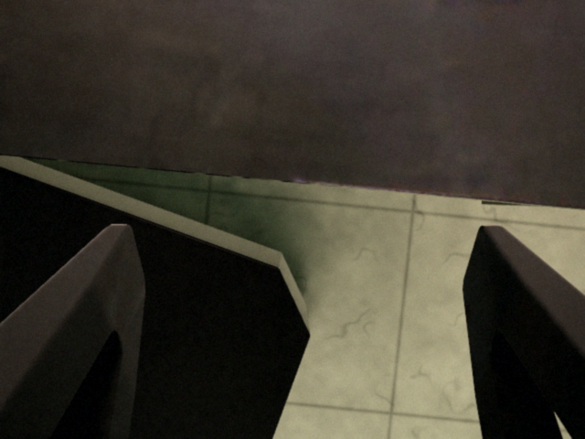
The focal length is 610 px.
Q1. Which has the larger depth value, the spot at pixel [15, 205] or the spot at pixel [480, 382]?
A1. The spot at pixel [15, 205].

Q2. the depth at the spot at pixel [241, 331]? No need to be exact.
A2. 71 centimetres.

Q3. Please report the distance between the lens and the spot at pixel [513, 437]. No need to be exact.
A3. 8 centimetres.

